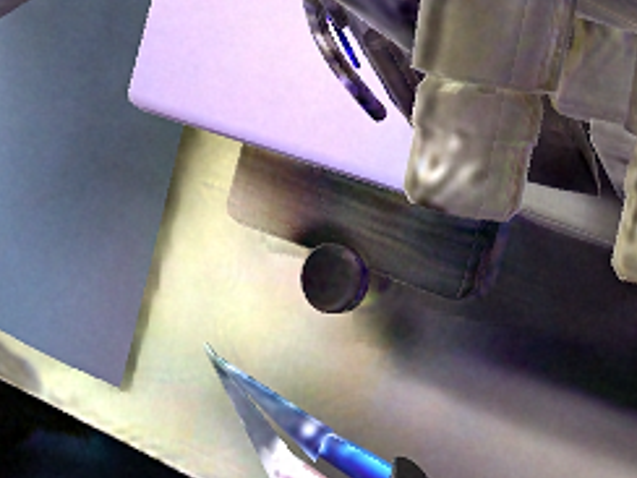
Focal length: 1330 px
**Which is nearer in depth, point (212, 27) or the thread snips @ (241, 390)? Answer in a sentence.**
The nearer one is point (212, 27).

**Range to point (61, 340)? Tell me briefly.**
Looks like 49.4 cm.

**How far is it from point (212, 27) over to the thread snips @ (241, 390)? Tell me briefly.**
Just about 12.3 cm.

